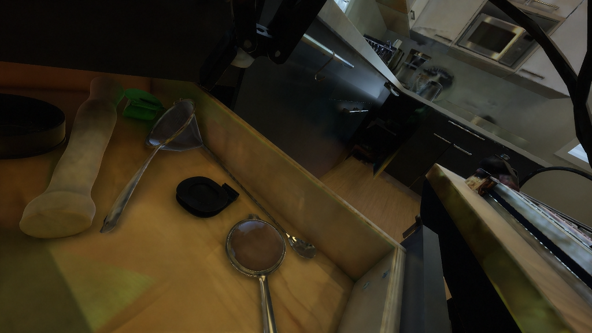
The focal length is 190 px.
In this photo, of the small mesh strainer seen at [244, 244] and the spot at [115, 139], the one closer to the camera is the small mesh strainer seen at [244, 244].
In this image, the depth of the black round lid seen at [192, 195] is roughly 0.250 metres.
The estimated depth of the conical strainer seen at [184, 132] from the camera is 0.292 metres.
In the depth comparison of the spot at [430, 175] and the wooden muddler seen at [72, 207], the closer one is the wooden muddler seen at [72, 207].
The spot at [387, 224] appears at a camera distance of 1.569 metres.
